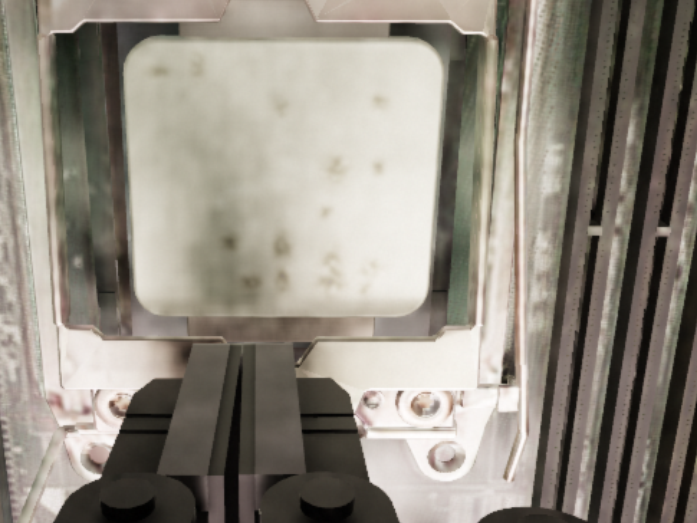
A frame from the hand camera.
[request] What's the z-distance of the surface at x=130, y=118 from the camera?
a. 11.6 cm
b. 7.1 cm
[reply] a. 11.6 cm
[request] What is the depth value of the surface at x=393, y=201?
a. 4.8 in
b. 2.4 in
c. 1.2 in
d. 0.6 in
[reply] a. 4.8 in
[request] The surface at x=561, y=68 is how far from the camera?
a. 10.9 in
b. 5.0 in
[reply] b. 5.0 in
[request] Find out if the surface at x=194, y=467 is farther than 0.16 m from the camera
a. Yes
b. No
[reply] b. No
